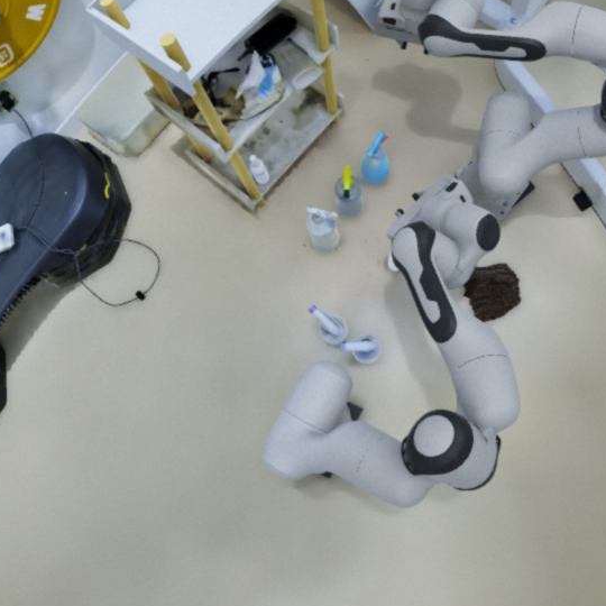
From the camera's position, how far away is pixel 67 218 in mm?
1355

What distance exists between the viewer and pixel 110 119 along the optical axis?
153.2cm

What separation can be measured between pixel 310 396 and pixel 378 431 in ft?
0.51

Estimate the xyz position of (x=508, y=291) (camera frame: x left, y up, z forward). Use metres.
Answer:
(-0.548, 0.031, 1.409)

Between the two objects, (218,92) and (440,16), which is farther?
(218,92)

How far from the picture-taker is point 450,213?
105.7cm

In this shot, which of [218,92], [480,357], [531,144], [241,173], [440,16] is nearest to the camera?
[480,357]

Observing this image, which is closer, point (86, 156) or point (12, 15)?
point (12, 15)

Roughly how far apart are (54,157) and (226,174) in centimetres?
49.1

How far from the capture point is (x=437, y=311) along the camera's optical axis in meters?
0.94

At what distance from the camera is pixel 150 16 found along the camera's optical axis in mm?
928

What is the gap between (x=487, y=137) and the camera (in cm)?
111.8

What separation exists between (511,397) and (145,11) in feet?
3.15

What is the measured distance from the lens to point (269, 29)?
3.964ft

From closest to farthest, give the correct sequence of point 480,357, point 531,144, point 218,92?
point 480,357 < point 531,144 < point 218,92

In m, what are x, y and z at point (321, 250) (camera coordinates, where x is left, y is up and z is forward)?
(-0.050, 0.141, 1.498)

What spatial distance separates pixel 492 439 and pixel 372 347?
17.54 inches

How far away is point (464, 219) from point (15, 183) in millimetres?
1198

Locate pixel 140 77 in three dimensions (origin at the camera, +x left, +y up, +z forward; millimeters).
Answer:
(500, 679, 1545)

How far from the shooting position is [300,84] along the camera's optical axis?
1.20m

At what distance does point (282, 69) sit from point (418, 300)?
64.0 cm

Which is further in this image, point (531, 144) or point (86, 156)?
point (86, 156)

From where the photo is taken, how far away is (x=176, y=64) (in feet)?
2.69
